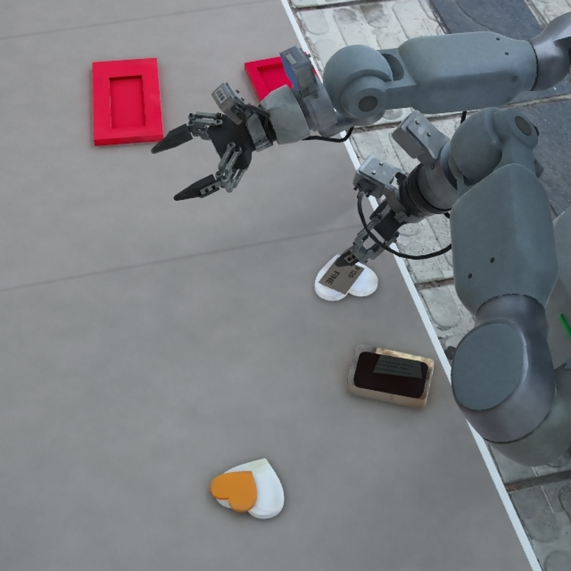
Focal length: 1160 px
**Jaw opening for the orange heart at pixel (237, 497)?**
Roughly 0.06 m

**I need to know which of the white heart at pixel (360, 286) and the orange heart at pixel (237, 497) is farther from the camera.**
The white heart

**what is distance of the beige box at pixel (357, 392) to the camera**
Roughly 1.51 m

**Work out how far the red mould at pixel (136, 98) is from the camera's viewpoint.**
Roughly 1.91 m

